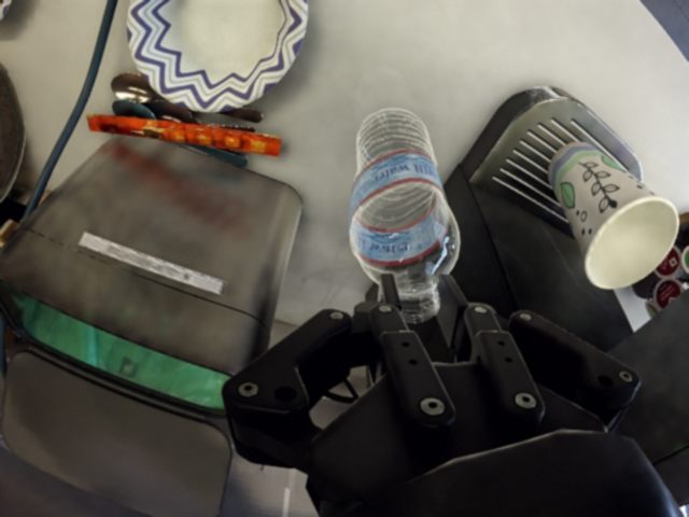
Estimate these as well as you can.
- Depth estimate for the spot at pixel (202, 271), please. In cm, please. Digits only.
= 23.9
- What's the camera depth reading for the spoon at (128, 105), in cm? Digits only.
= 26.8
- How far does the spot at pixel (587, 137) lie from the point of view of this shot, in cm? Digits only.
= 25.0
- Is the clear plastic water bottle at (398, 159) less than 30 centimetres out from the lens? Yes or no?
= Yes
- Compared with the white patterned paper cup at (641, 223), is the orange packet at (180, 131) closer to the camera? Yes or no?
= No
